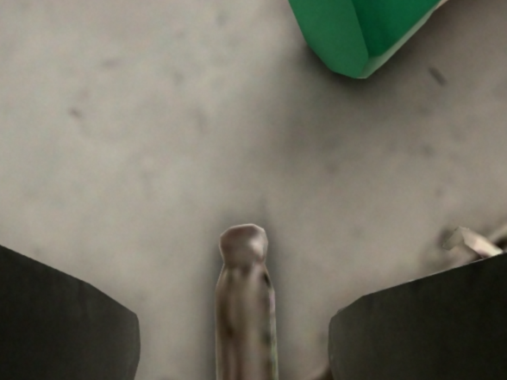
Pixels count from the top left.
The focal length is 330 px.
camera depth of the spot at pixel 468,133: 3 inches.
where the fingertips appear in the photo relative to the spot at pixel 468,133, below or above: Below.
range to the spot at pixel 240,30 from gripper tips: 3 inches.
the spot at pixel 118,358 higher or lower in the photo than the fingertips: Lower.
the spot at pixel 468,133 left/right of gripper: Right.
